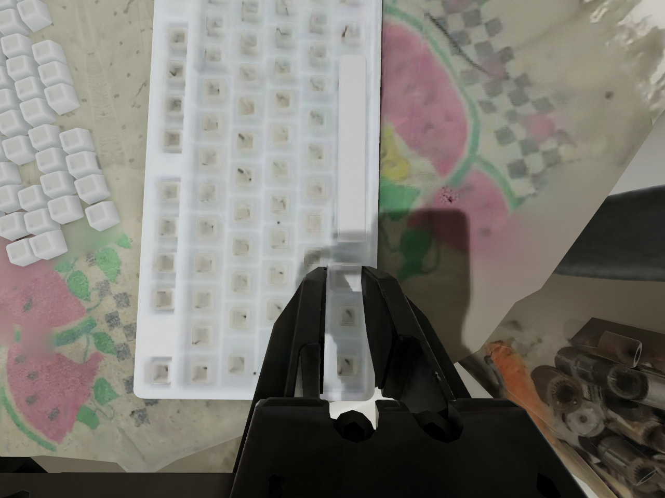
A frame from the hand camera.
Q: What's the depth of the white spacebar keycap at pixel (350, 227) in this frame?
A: about 0.115 meters
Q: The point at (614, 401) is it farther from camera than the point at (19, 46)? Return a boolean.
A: true
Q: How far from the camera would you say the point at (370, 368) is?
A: about 0.114 meters
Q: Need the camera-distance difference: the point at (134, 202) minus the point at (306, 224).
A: about 0.023 meters
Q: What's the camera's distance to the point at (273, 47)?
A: about 0.122 meters
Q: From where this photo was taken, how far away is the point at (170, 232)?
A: about 0.117 meters
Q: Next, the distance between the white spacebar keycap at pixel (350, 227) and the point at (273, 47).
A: about 0.114 meters
